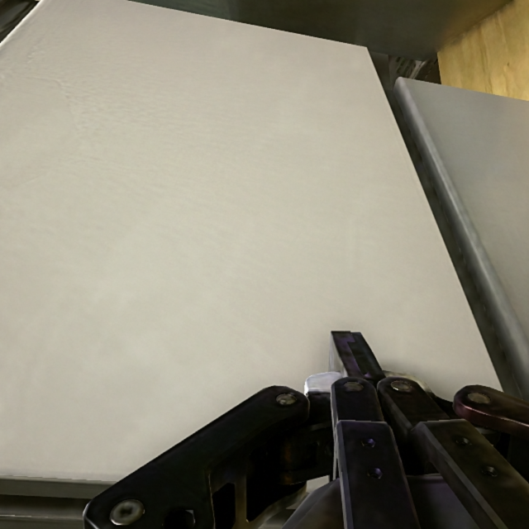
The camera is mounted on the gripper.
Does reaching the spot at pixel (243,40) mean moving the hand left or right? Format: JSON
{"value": "left"}
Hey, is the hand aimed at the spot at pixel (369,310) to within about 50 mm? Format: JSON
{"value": true}
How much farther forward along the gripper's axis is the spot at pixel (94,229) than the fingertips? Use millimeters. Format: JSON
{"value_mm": 47}
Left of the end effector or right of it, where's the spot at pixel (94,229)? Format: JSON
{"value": "left"}
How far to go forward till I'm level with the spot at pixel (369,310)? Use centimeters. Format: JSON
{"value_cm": 3.3}
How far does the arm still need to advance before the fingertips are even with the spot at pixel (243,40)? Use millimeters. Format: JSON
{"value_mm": 253}
